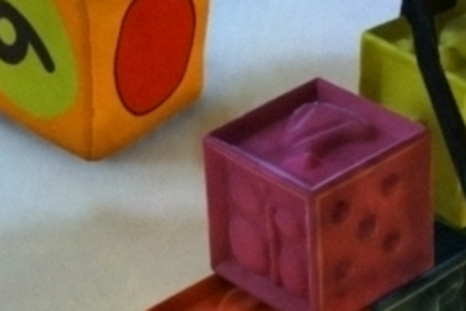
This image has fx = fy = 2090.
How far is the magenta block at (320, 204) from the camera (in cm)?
68.4
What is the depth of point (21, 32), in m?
0.874
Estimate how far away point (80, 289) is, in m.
0.797
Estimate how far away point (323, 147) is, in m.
0.667
